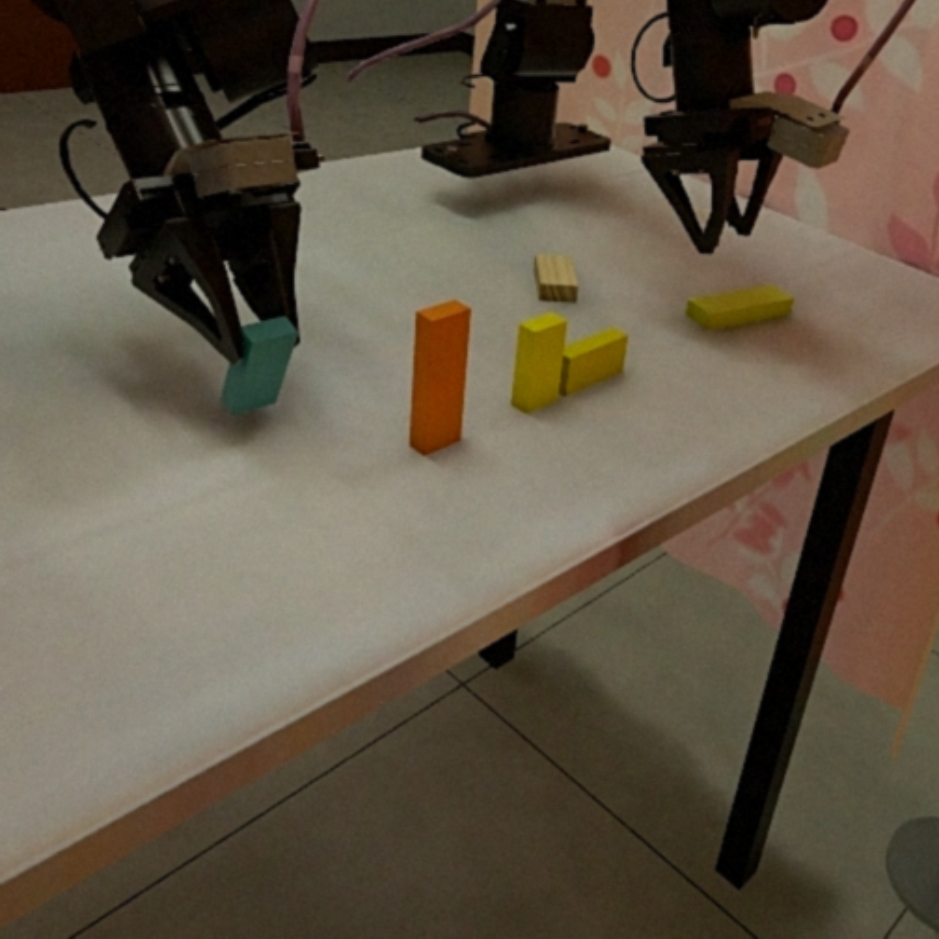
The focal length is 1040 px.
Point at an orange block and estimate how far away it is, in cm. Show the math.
Position in the image: (446, 379)
Edge pixels: (411, 376), (465, 379)
Apparent size = √((465 - 411)² + (379 - 376)²) = 54 px
Real size ≈ 3.2 cm
Distance = focal length · real size / apparent size = 1040 · 3.2 / 54 = 61.6 cm
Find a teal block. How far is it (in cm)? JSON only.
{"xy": [269, 362], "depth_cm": 59.2}
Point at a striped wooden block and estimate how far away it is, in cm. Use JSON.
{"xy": [563, 280], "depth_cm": 82.1}
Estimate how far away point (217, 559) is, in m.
0.509
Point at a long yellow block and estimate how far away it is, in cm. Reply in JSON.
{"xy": [718, 312], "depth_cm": 80.7}
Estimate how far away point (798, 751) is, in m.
1.417
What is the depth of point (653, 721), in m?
1.431
